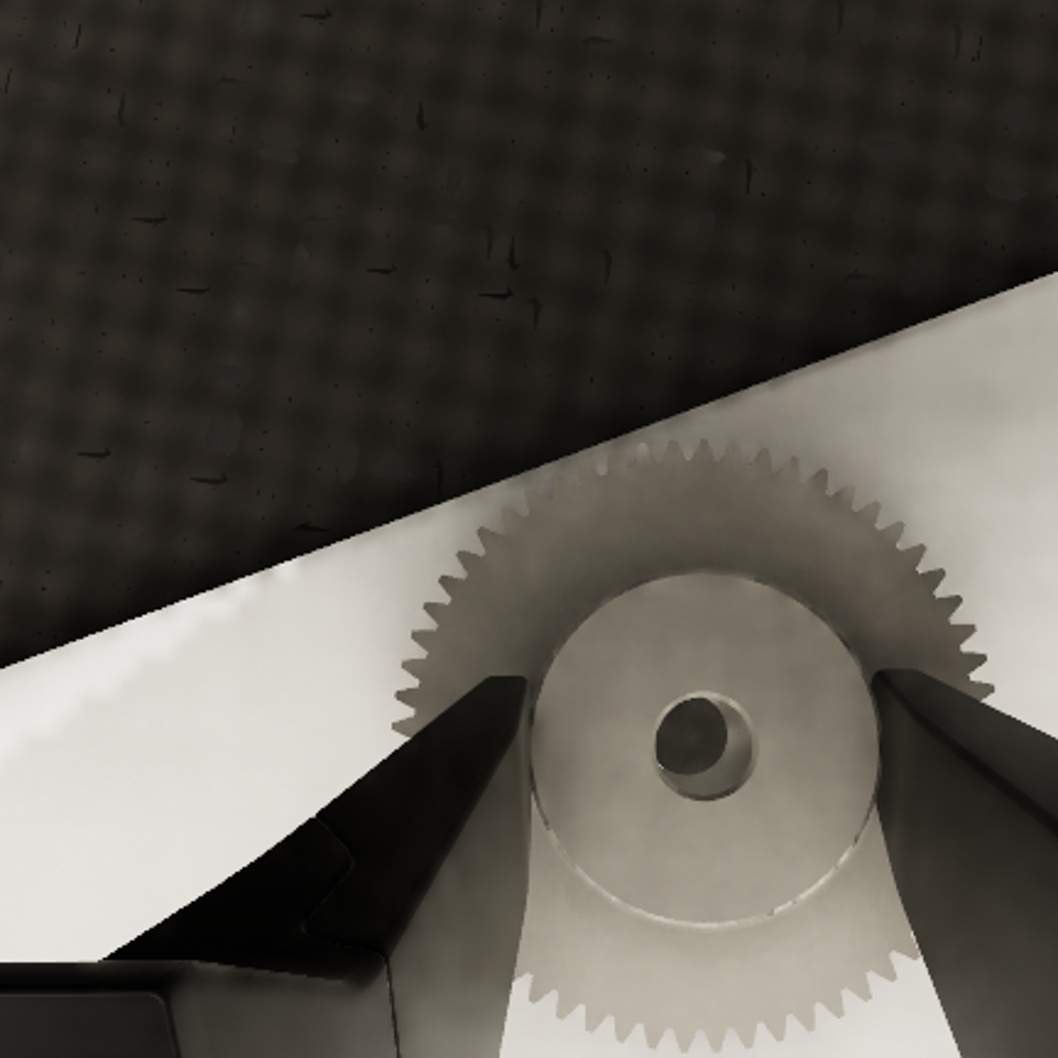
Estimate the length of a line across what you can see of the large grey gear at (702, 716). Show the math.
Real span: about 6.1 cm
Endpoints: (578, 461), (842, 1000)
Span in the image = sqrt((842 - 578)^2 + (1000 - 461)^2) = 600 px
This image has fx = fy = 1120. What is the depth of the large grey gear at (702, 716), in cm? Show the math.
Distance = focal length * real span / span in the image = 1120 * 6.1 / 600 = 11.4 cm
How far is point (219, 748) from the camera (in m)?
0.143
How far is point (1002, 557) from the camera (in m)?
0.142
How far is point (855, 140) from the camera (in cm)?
15.5
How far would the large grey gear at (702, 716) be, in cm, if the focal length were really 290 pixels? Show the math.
Distance = focal length * real span / span in the image = 290 * 6.1 / 600 = 2.9 cm
